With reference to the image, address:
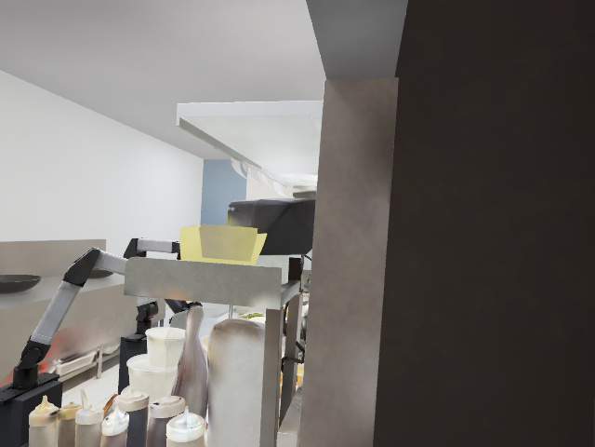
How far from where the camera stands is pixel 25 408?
3.497 ft

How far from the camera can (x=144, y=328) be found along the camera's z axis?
1.710 meters

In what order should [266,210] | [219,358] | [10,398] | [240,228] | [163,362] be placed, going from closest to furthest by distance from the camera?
[240,228] < [266,210] < [219,358] < [163,362] < [10,398]

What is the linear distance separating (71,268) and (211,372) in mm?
661

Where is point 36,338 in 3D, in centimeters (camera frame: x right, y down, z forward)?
(-79.7, 35.1, 112.6)

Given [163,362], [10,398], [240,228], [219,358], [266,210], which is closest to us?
[240,228]

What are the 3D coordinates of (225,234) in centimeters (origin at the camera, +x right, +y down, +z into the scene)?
(-13.6, 2.0, 69.5)

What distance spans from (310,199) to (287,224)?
3.74 inches

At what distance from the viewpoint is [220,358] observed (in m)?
0.781

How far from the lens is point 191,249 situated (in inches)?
28.76

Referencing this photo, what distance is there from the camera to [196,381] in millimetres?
800

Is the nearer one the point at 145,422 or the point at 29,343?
the point at 145,422

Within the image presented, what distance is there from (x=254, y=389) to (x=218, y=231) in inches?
13.91

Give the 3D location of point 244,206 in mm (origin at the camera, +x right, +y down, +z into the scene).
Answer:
(-112, -36, 774)

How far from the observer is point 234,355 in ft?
2.522

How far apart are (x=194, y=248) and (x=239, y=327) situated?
197 mm

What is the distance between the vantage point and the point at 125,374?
1.673 m

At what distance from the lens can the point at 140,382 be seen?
35.77 inches

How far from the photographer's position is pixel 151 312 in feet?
5.583

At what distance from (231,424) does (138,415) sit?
0.614 feet

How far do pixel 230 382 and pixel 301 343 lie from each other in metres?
0.657

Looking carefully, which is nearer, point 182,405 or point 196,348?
point 182,405

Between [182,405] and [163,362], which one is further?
[163,362]
